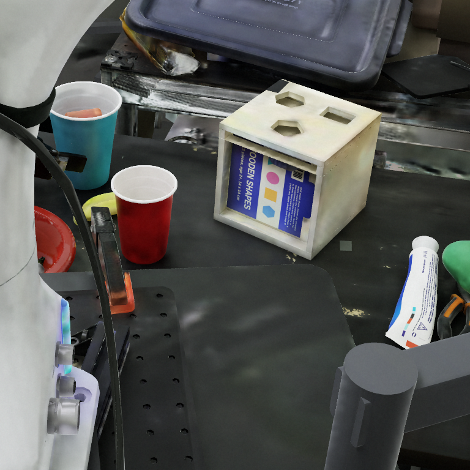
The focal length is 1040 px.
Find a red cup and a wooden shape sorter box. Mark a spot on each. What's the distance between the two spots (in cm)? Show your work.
Red cup: pixel (153, 215), depth ≈ 116.2 cm
Wooden shape sorter box: pixel (270, 210), depth ≈ 124.2 cm
Gap across the image ≈ 14.0 cm
Depth gap = 124.2 - 116.2 = 8.0 cm
Total distance = √(gap across the image² + depth gap²) = √(14.0² + 8.0²) = 16.1 cm
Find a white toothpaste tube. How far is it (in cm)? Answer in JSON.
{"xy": [401, 329], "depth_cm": 109.9}
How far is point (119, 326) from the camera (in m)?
0.805
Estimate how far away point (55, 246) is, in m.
1.178
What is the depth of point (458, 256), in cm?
114.6
